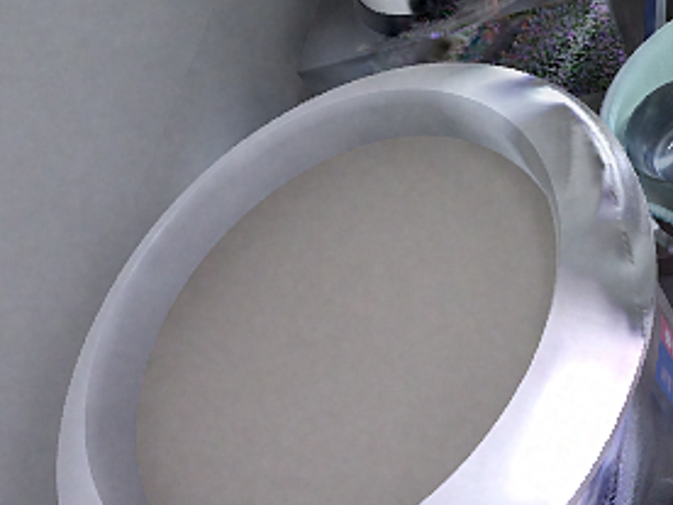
The camera sees the surface at (x=213, y=376) at a depth of 1.080 metres.
The surface at (x=527, y=84) lies at roughly 1.011 metres from the camera.
In this image, the depth of the surface at (x=671, y=357) is roughly 0.952 metres.
Along the camera's viewing axis, the surface at (x=618, y=403) is 0.756 metres out.
